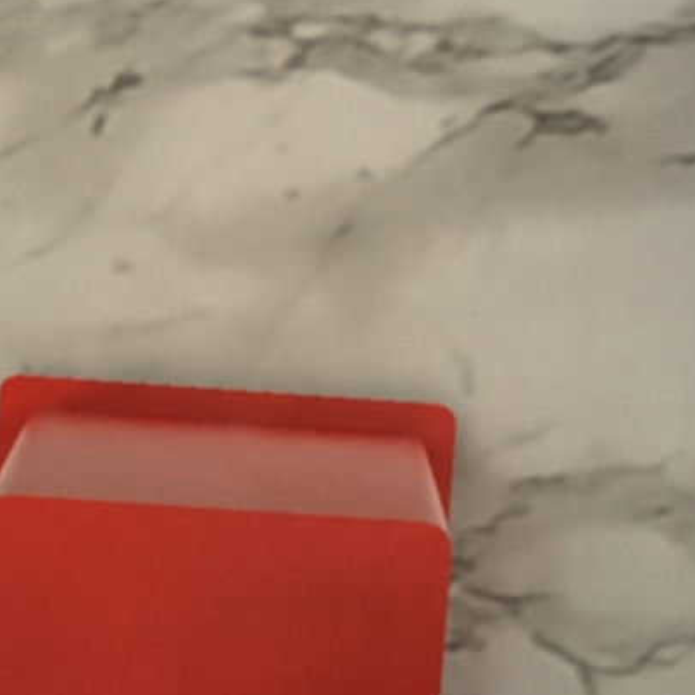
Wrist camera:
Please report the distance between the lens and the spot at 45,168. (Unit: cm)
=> 30.2 centimeters
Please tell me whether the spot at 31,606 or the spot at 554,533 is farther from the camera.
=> the spot at 554,533
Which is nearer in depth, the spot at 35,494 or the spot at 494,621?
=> the spot at 35,494
